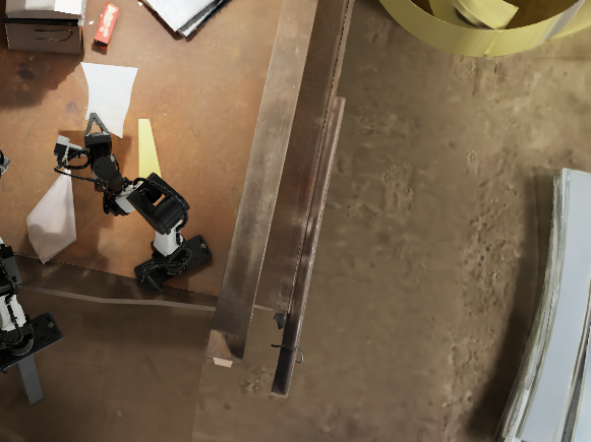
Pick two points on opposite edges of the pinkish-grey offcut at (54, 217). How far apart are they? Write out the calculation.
Physical size ~ 12.4 cm
Edges: (26, 221), (74, 216)
Apparent size = sqrt((74 - 26)**2 + (221 - 216)**2) = 48 px
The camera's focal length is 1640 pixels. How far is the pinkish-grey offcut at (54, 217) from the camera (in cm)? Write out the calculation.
Depth = focal length * physical size / apparent size = 1640 * 12.4 / 48 = 423.7 cm
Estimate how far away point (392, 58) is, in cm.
526.8
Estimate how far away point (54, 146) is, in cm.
434.8
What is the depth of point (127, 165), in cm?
434.1
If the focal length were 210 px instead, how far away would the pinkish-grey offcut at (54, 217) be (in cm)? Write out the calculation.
Depth = focal length * physical size / apparent size = 210 * 12.4 / 48 = 54.2 cm
